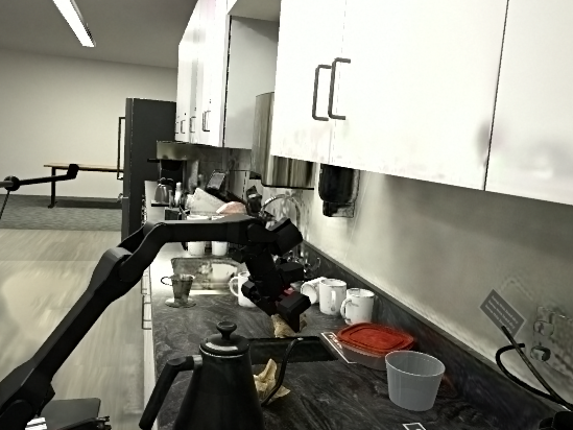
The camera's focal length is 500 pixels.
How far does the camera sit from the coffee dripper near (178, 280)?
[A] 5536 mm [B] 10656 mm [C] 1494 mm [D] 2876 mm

C

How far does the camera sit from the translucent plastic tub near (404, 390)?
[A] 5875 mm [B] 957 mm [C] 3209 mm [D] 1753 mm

B

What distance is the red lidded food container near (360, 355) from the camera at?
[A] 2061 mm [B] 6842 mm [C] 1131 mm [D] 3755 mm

C

